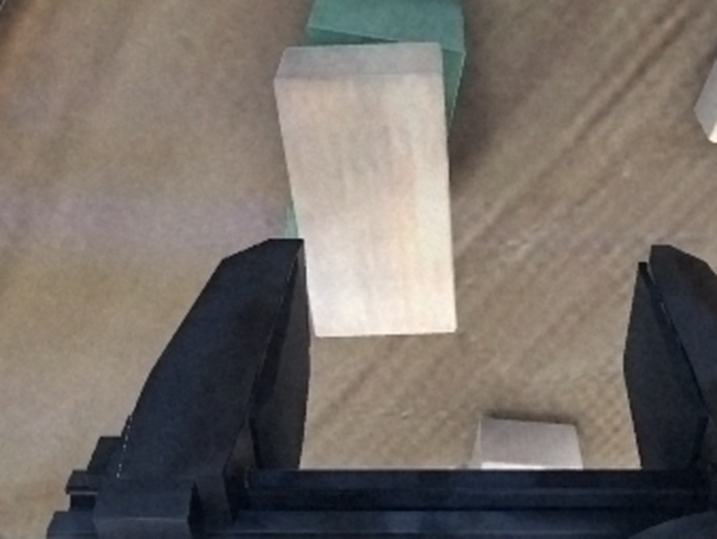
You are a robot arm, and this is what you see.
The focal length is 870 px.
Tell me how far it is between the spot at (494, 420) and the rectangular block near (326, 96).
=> 14.1 cm.
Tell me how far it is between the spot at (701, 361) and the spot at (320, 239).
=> 8.3 cm.
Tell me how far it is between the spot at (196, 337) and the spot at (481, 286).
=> 12.7 cm.
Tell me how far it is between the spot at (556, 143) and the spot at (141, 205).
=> 10.5 cm.
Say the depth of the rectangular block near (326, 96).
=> 15.4 cm.
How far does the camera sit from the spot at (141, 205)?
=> 22.6 cm.
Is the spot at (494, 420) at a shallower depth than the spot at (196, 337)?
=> No.
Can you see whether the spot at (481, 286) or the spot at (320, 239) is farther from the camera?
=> The spot at (481, 286).
